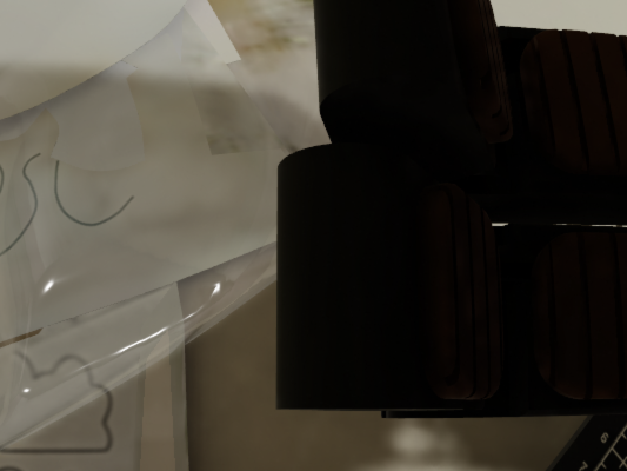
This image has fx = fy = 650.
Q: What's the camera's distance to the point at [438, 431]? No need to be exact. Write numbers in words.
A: Thirteen centimetres
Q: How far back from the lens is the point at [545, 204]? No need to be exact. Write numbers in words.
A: Seven centimetres
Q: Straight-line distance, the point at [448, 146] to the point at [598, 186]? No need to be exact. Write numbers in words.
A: Two centimetres
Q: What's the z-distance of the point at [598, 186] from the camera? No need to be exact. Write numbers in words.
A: Seven centimetres
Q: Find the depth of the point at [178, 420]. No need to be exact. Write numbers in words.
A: Twelve centimetres
